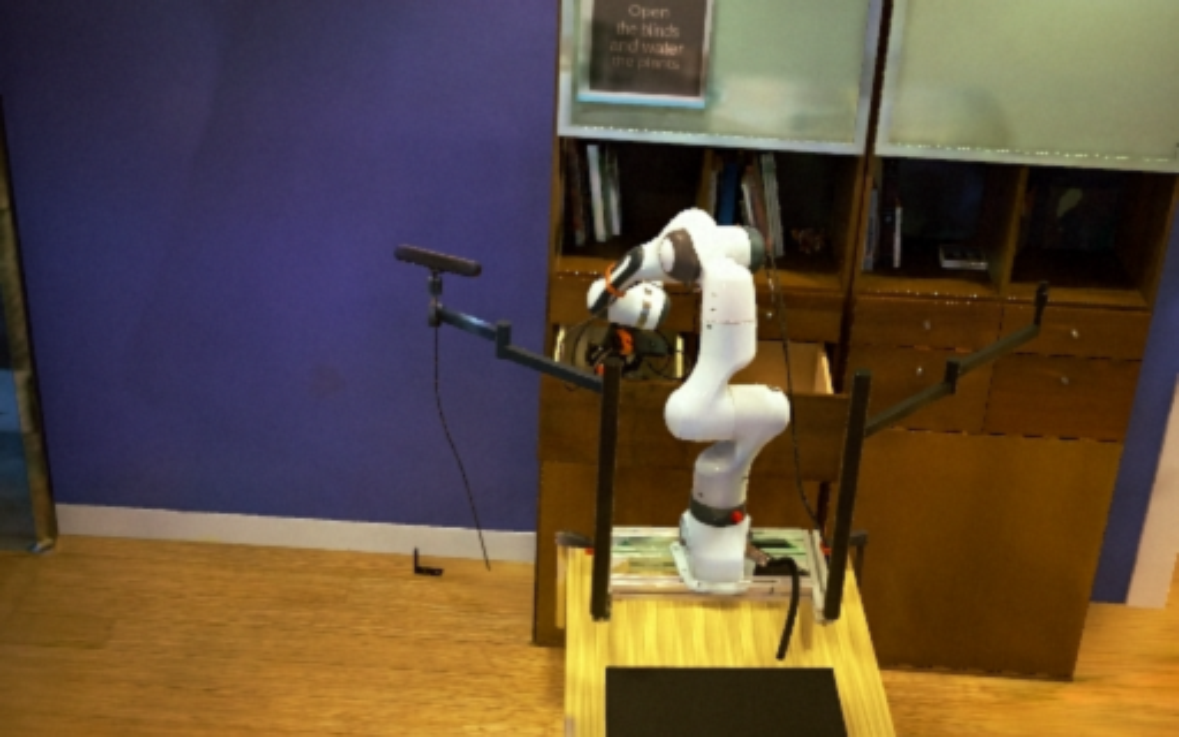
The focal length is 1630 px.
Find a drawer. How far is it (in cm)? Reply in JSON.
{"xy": [959, 335], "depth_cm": 390.5}
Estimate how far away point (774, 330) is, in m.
3.927
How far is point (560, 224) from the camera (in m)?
3.900
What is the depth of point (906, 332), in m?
3.908
